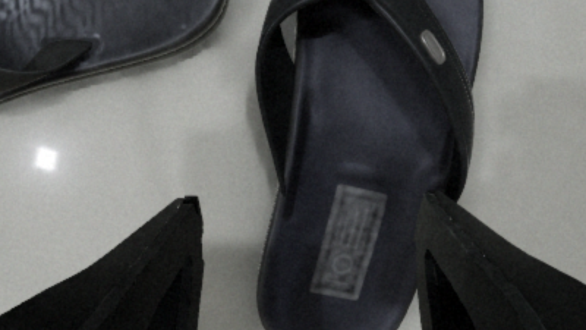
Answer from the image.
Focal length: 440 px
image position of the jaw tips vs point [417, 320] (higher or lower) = higher
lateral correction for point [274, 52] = left
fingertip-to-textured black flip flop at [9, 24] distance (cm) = 21.8
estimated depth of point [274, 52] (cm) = 20.6
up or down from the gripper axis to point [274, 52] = down
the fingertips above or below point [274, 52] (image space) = below
